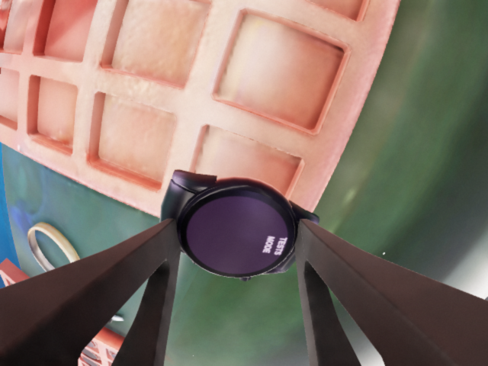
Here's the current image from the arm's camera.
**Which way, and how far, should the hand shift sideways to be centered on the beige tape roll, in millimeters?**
left by 176

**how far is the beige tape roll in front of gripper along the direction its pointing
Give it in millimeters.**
83

